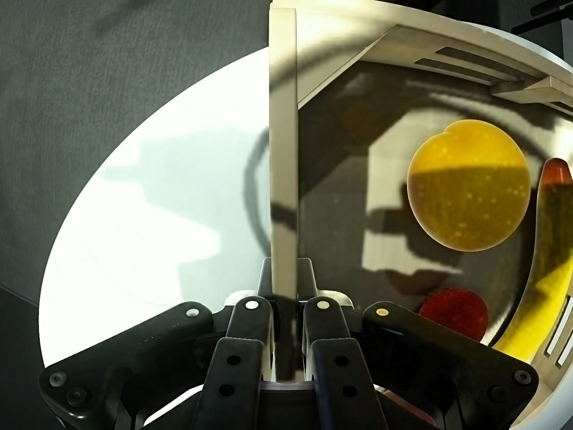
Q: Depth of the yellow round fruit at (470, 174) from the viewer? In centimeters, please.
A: Somewhere near 8.7 centimeters.
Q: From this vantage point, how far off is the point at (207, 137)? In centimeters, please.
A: 14.6 centimeters, roughly.
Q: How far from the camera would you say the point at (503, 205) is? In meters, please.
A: Depth: 0.083 meters.
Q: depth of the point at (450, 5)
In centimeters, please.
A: Roughly 70.9 centimeters from the viewpoint.
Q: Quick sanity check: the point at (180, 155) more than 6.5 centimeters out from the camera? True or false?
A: true
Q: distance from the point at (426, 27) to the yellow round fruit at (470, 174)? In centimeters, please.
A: Estimated: 5.5 centimeters.
